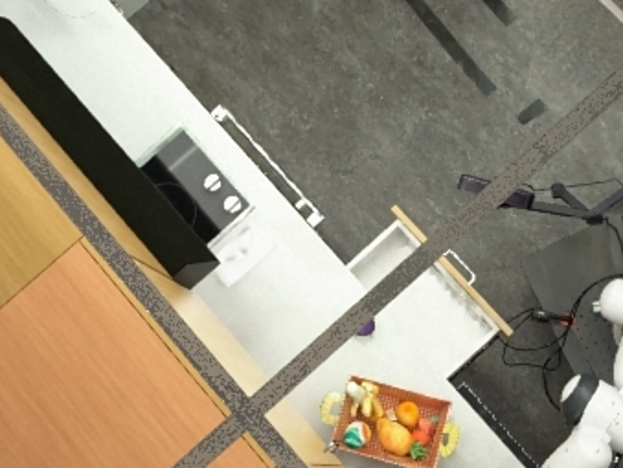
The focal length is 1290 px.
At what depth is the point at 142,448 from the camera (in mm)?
2018

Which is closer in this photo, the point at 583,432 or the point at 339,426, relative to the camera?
the point at 583,432

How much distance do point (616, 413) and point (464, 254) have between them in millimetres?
1525

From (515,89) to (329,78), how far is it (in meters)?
0.619

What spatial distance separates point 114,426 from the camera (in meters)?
2.030

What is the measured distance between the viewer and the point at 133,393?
203.5cm

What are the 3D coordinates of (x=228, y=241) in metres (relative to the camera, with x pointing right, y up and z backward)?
(-0.213, -0.019, -3.363)

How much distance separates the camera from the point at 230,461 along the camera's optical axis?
199.4 centimetres

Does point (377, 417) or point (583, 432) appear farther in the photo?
point (377, 417)

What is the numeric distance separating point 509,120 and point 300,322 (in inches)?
50.19

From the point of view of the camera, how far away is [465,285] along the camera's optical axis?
3.289 metres

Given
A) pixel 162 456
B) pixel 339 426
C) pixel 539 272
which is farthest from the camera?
pixel 539 272

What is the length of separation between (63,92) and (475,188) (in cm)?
93.2

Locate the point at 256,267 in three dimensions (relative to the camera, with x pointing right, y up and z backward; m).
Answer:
(-0.141, -0.085, -3.340)

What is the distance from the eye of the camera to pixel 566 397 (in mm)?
2688

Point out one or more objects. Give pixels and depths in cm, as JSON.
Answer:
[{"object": "large orange fruit", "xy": [394, 432], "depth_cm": 312.0}, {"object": "white paper", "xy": [232, 254], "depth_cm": 334.6}]

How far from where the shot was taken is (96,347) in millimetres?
2057

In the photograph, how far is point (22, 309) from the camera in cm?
208.7
